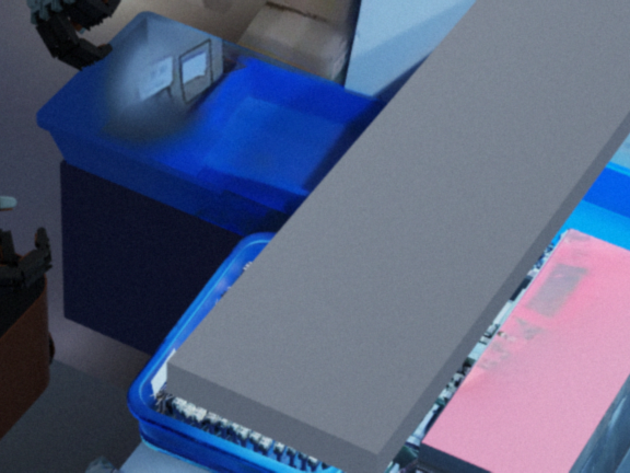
Prompt: What's the camera depth reading for the point at column 604, row 231? [feet] Leave out the unit.
Response: 11.4

Prompt: Find which of the point at column 34, row 359 and the point at column 196, row 304 lies farther from the camera.
Response: point at column 34, row 359

Prompt: Report the depth value at the point at column 210, row 188. [feet] Leave out the unit.
Response: 12.8

Prompt: Estimate depth: the point at column 346, row 126. [feet] Leave out the unit.
Response: 13.5

Prompt: Distance between the point at column 150, row 18 and the point at column 604, row 231 please
[feet] Leave out the unit.
Response: 3.5

